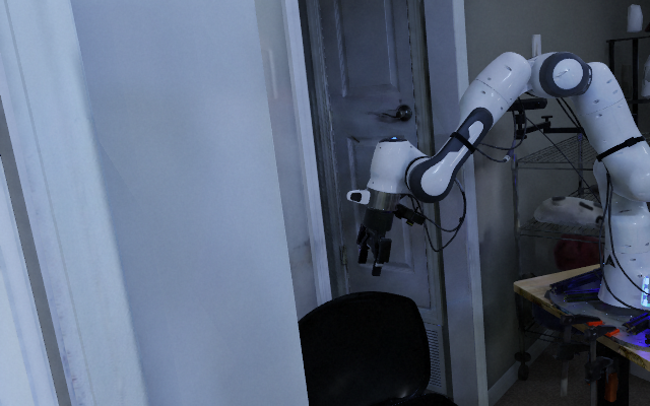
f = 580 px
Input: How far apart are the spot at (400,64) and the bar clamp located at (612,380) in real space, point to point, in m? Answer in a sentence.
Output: The direct distance between the spot at (400,64) and the bar clamp located at (612,380) works out to 1.43 meters.
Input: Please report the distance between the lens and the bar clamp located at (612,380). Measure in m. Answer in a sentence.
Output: Judging by eye, the bar clamp located at (612,380) is 1.44 meters from the camera.
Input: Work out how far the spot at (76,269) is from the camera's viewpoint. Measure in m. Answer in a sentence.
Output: Measured from the camera, the spot at (76,269) is 0.51 meters away.
